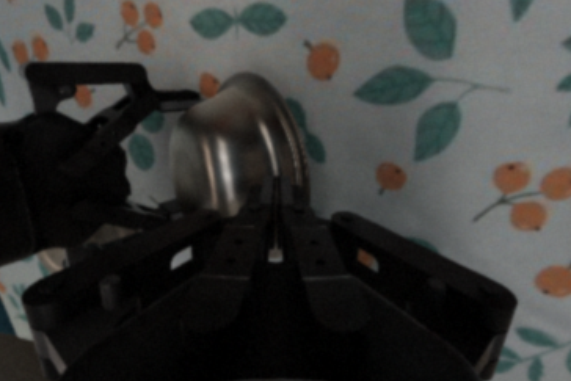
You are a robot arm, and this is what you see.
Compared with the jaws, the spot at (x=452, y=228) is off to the right.
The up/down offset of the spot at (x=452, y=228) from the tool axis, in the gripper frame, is 2 inches down.
